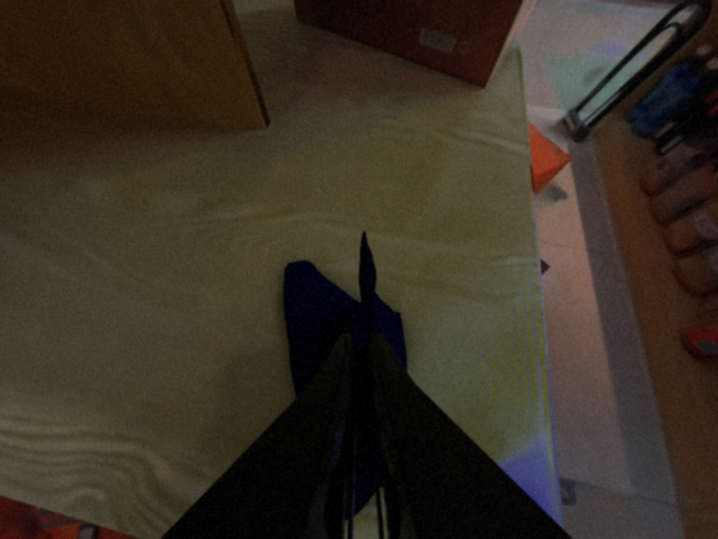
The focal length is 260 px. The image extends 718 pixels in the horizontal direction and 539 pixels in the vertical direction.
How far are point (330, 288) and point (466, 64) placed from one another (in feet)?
1.104

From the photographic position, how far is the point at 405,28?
1.079 feet

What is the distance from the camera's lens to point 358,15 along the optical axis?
1.136 feet

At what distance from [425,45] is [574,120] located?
1.009m

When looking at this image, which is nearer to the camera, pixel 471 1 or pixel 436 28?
pixel 471 1

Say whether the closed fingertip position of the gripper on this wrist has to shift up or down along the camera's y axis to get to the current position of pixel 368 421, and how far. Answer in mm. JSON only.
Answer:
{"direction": "down", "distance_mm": 22}

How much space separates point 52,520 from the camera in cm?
47.6

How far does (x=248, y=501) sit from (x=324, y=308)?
0.163 meters

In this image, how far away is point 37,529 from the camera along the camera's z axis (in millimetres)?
418

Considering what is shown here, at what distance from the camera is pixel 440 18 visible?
0.993 ft

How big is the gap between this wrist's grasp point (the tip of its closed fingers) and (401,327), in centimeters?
9.6

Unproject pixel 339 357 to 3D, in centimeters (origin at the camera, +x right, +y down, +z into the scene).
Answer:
(-0.6, 2.7, 7.7)

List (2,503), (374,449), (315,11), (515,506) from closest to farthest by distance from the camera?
(515,506) < (374,449) < (315,11) < (2,503)

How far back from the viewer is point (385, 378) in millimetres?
66

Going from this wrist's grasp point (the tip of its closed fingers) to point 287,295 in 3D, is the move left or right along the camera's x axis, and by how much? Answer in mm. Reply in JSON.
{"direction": "left", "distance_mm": 57}

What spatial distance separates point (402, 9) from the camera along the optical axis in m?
0.316

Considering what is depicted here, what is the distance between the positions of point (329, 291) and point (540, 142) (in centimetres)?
44.9

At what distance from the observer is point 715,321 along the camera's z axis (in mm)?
551

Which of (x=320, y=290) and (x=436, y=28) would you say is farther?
(x=436, y=28)

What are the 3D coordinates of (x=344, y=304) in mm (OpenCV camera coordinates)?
(-11, 28, 200)

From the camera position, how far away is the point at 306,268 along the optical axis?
0.214 metres

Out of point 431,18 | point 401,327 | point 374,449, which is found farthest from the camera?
point 431,18

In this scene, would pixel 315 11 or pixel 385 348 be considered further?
pixel 315 11

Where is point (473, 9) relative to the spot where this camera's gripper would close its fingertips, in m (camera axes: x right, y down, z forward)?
(0.126, -0.315, 0.183)

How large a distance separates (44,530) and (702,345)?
4.330ft

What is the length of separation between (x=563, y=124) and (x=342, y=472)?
4.599 ft

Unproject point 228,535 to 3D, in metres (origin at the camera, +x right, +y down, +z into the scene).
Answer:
(-0.016, 0.032, 0.031)
